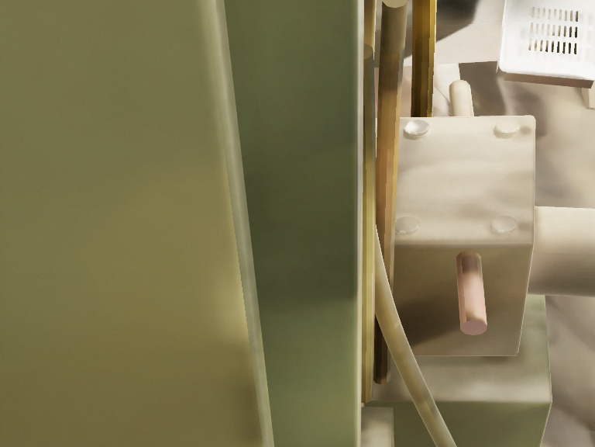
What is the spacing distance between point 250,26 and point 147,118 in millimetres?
46

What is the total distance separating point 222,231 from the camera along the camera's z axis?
383 millimetres

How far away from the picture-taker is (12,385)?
47.3cm

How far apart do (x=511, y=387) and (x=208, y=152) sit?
427 mm

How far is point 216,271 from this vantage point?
0.401 meters

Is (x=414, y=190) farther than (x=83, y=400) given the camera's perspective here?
Yes

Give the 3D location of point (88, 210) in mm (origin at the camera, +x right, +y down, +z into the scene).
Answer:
(-77, -5, 379)

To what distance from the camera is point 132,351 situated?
0.446 m

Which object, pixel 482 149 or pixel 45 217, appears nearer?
pixel 45 217

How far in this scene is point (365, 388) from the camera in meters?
0.665

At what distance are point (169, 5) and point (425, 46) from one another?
40.5cm

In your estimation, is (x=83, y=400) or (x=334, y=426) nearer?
(x=83, y=400)

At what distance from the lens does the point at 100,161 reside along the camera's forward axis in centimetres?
35.9

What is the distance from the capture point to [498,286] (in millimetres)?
659

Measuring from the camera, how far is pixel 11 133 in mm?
352

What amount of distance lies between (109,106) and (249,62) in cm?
5.0

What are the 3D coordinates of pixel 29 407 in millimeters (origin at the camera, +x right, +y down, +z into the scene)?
(-127, 88, 487)
